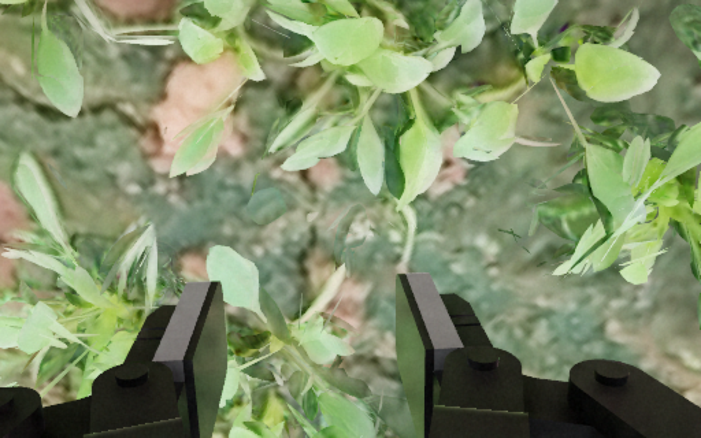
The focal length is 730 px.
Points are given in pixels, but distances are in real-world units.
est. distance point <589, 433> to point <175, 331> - 7.1cm.
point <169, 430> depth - 9.1cm.
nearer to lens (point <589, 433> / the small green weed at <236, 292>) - Point <589, 433>.
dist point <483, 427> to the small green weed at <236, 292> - 17.5cm.
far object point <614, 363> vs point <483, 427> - Point <614, 363>.
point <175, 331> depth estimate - 13.0cm.
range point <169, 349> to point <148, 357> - 0.8cm.
